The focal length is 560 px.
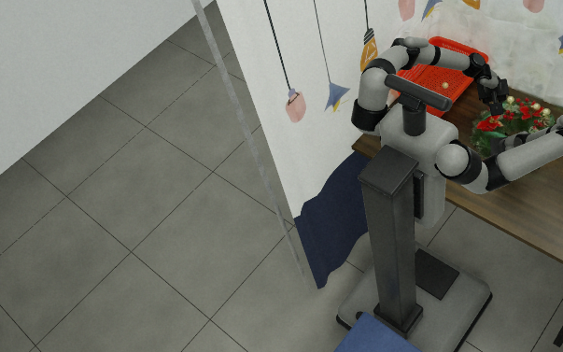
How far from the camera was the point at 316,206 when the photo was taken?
214.5 cm

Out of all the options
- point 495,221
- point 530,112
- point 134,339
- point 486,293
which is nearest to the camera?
point 495,221

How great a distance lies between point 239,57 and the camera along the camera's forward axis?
4.637 ft

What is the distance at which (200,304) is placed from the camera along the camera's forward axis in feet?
8.865

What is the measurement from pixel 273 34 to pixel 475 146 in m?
0.945

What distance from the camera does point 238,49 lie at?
4.583ft

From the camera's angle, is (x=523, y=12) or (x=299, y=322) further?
(x=299, y=322)

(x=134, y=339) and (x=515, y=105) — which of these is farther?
(x=134, y=339)

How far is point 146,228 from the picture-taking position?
301.8cm

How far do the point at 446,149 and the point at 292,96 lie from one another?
50.8cm

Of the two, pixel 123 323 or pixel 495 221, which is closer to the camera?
pixel 495 221

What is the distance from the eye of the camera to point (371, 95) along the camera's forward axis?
148.4 centimetres

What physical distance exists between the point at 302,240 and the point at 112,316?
1132mm

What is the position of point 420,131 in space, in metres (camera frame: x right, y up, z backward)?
(0.358, 0.115, -1.436)

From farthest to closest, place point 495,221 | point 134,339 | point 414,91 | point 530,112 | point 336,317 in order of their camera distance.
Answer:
1. point 134,339
2. point 336,317
3. point 530,112
4. point 495,221
5. point 414,91

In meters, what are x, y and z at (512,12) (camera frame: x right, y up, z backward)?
(0.797, 0.565, -1.900)

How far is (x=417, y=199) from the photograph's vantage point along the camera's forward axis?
1.598 m

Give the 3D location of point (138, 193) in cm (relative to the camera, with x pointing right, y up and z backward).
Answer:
(-78.5, -9.7, -316.1)

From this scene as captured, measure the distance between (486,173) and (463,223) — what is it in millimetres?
1268

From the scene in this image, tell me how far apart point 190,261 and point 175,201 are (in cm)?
39.0

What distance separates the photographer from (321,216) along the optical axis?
220.9cm

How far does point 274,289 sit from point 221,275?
0.281 m

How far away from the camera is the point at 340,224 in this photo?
7.884ft
